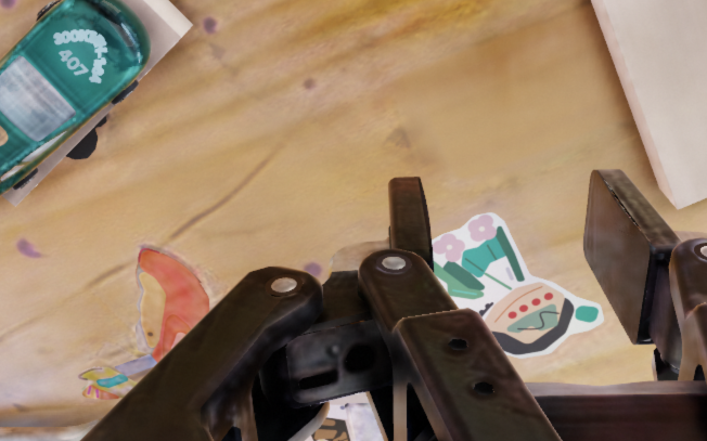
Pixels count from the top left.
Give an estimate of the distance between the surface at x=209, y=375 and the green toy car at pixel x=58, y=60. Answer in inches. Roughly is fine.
Around 5 in
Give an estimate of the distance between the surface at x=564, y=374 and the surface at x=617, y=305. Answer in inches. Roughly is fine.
Around 5 in
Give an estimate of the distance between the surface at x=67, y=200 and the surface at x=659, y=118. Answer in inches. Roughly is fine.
Around 7 in
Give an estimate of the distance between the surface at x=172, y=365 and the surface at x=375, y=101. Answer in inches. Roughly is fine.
Around 5 in
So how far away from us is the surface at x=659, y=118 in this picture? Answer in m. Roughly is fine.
Around 0.20 m
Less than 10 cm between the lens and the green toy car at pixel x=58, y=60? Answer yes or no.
No
